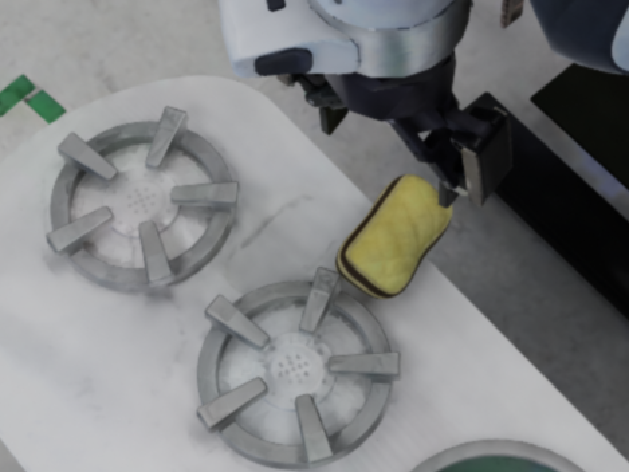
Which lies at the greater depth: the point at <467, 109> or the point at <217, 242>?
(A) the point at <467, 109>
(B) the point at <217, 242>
A

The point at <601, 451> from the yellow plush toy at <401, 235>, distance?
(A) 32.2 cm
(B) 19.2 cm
B

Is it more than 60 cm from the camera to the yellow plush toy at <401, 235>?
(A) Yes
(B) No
A

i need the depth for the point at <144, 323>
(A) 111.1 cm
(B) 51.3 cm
A

